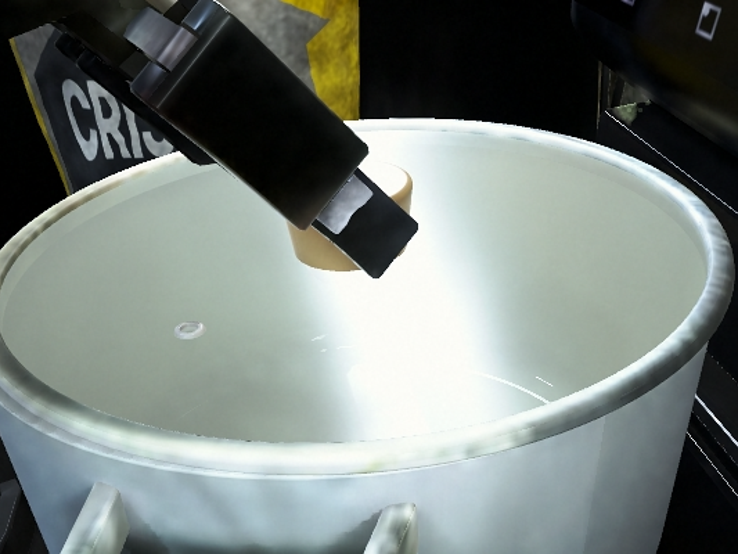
**Question:** Determine whether the surface at 27,54 is positioned at a distance of less than 400 mm from the camera.
**Answer:** no

**Question:** Between the surface at 63,166 and the surface at 146,94, what's closest to the camera?
**Answer:** The surface at 146,94 is closer to the camera.

**Question:** nearer the camera? the surface at 86,449 or the surface at 398,13
**Answer:** The nearer one is the surface at 86,449.

**Question:** what depth is the surface at 345,219 at
(in mm)
**Answer:** Somewhere near 275 mm.

